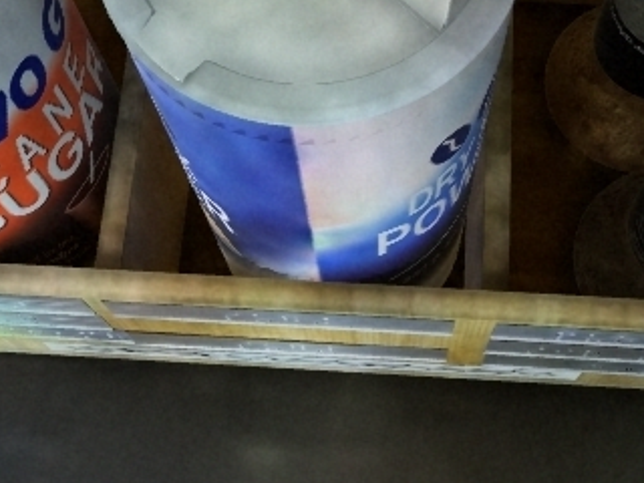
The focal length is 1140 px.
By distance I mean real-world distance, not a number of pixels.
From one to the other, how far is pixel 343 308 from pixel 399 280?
0.02 m

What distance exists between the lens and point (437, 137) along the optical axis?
0.710ft

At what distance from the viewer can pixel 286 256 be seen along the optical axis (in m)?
0.27

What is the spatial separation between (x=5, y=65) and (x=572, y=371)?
0.19 metres

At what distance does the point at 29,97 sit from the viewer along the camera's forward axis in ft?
0.81

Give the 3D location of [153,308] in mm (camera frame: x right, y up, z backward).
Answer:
(-43, -17, -296)

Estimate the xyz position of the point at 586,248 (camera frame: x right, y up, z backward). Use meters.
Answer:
(0.082, -0.002, -0.351)

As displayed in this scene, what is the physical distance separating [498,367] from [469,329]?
46mm

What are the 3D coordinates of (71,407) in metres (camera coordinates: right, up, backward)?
(-0.079, -0.052, -0.371)

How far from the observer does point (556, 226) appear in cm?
37.0

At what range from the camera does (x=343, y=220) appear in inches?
9.52

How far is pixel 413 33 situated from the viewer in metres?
0.19

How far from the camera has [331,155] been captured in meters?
0.20

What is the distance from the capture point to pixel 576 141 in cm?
36.7

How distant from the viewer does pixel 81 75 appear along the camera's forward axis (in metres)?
0.27

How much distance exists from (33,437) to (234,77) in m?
0.21
